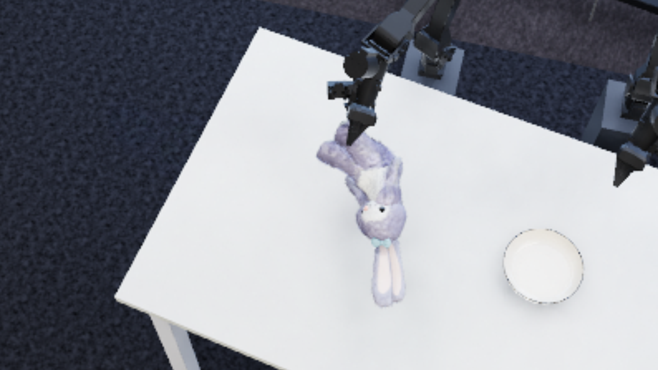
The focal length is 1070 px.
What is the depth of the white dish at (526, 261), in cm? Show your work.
Actual span ~ 17.5 cm
Edge pixels: (503, 267), (583, 267)
Apparent span = 583 - 503 = 80 px
Depth = focal length * actual span / apparent span = 1070 * 17.5 / 80 = 234.1 cm
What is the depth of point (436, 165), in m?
2.533
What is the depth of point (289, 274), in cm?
240.5
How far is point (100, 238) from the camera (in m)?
3.259
